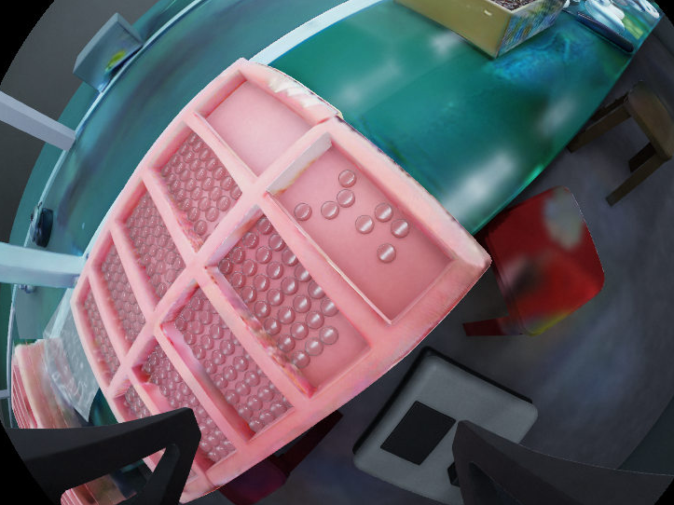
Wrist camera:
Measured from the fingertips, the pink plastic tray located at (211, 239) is 0.177 m away.
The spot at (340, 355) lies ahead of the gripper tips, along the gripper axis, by 0.117 m.
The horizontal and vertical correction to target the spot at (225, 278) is 0.100 m left and 0.023 m up.
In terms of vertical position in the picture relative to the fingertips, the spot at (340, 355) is further up.
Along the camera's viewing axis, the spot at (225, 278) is 0.213 m out.
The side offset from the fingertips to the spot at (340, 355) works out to 0.001 m right.
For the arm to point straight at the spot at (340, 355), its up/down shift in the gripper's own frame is 0.029 m down.
